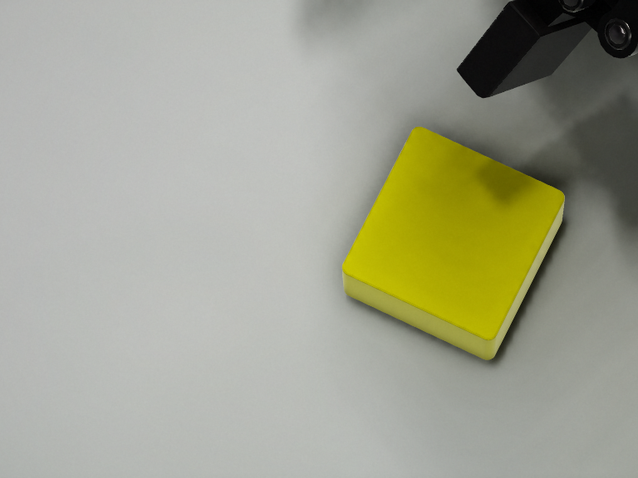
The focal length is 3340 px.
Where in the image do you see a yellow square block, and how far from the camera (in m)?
(477, 251), 0.586 m

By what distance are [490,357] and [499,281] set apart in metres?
0.016

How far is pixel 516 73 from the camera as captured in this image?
535 millimetres

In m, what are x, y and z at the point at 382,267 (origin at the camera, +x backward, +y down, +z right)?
(-0.586, 0.005, 0.011)

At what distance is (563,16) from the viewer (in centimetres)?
52.8

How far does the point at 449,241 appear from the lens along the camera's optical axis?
0.587 metres

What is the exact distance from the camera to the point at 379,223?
0.588 metres

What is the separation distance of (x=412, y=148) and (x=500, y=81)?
0.200ft

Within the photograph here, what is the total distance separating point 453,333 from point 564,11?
0.270 ft

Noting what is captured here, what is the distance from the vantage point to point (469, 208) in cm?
58.9

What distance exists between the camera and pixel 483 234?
0.587 m

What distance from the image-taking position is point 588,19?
52.3cm

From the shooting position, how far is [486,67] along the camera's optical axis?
53.4 centimetres

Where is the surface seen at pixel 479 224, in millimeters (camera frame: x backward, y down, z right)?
(-588, -3, 28)

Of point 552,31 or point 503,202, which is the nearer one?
point 552,31
